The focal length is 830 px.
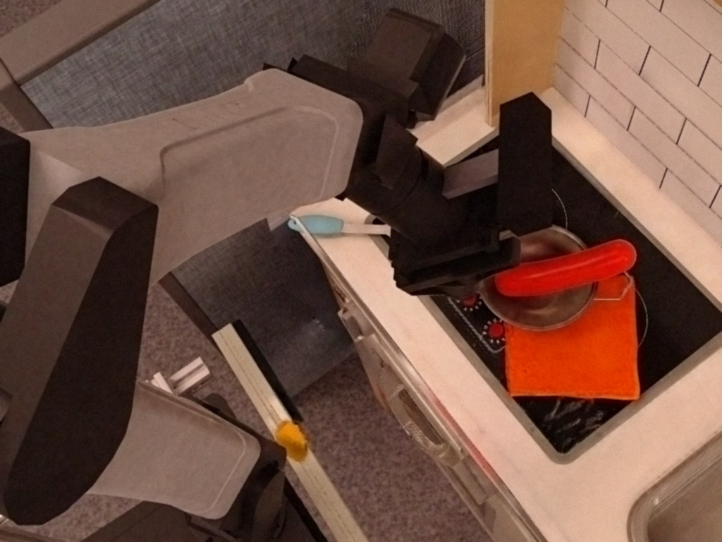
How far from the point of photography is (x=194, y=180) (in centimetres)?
33.6

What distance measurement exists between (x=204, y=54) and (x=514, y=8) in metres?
0.25

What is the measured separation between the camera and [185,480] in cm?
46.1

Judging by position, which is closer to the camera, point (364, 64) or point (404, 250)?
point (364, 64)

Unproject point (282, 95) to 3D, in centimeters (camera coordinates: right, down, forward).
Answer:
(-3.9, -8.8, 41.8)

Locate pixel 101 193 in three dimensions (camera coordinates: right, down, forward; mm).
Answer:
(-88, -26, 281)

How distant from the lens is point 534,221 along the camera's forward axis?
0.52 meters

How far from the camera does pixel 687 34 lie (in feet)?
1.93

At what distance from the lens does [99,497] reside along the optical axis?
53.29 inches

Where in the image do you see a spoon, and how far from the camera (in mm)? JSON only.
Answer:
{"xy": [322, 227], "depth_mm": 761}

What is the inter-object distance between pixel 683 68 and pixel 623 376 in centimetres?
24.3

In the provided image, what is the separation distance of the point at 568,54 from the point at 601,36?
6.4 cm

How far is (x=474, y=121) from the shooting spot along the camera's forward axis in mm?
801

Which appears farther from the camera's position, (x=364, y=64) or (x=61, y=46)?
(x=61, y=46)

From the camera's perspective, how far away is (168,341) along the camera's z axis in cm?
145.2

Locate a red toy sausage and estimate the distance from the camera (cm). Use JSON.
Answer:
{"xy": [615, 263], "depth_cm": 64.9}

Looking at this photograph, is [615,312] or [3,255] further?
[615,312]

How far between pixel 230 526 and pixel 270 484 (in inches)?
1.40

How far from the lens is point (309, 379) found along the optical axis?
53.66 inches
